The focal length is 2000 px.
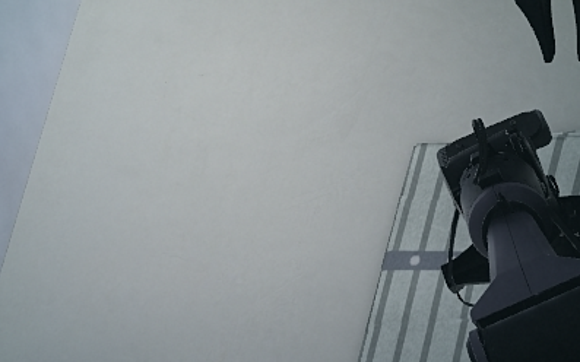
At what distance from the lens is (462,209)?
1408 millimetres

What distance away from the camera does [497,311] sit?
121.8 centimetres

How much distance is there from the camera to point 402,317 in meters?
1.814

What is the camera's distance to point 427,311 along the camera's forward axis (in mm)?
1808

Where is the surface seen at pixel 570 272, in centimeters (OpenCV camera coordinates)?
(17.1, 5.6, 121.7)

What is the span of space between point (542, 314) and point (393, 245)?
2.212 ft

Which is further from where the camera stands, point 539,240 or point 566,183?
point 566,183

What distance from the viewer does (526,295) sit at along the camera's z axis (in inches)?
47.91

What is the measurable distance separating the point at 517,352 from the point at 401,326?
2.048ft

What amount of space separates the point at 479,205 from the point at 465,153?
0.092 m

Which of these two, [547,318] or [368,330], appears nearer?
[547,318]

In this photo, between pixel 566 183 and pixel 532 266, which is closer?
pixel 532 266

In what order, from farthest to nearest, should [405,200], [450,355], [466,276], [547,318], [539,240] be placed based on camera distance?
[405,200], [450,355], [466,276], [539,240], [547,318]

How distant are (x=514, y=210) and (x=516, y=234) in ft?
0.133

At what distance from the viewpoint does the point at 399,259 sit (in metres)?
1.854

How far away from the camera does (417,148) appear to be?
1.928 metres

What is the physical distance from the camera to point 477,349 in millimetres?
1194

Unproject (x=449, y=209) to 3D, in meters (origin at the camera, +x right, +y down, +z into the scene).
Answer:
(0.149, 0.027, 1.868)

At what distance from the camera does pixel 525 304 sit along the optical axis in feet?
4.096

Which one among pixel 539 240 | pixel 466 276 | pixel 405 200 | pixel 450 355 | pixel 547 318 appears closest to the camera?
pixel 547 318

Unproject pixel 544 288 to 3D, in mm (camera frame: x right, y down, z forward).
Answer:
(155, 65, 1215)

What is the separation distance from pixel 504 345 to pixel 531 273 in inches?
2.47

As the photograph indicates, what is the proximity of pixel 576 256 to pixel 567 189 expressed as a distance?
0.949 ft
